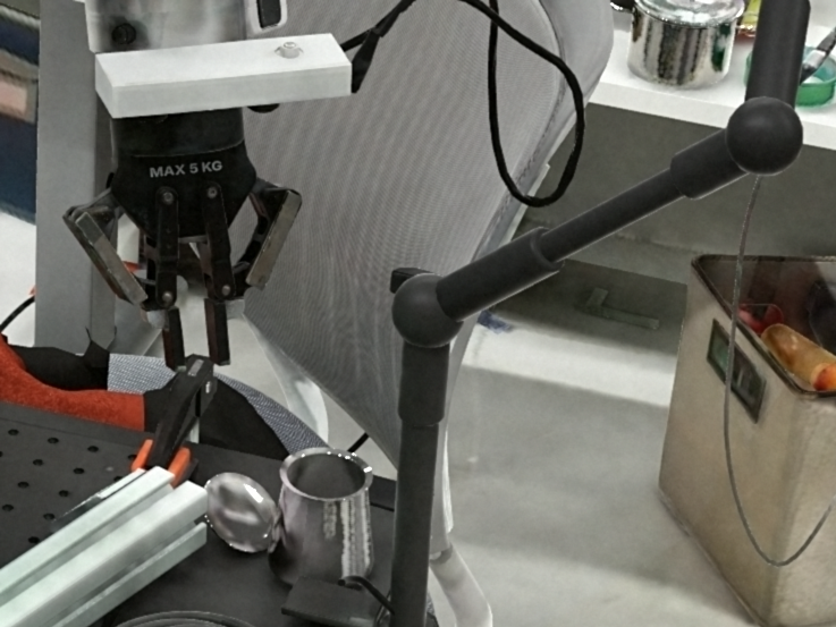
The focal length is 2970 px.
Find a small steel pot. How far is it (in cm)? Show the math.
Location: (326, 540)
Edges: (275, 517), (369, 516)
Apparent size = sqrt((369 - 275)**2 + (517 - 516)**2) = 94 px
Real size ~ 5.4 cm
Distance from the camera = focal length * real size / apparent size = 2970 * 5.4 / 94 = 170.6 cm
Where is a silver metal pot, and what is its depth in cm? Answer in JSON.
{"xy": [675, 56], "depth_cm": 262.3}
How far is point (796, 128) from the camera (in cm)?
140.5
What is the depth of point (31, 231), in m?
3.61
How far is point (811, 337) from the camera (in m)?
3.20
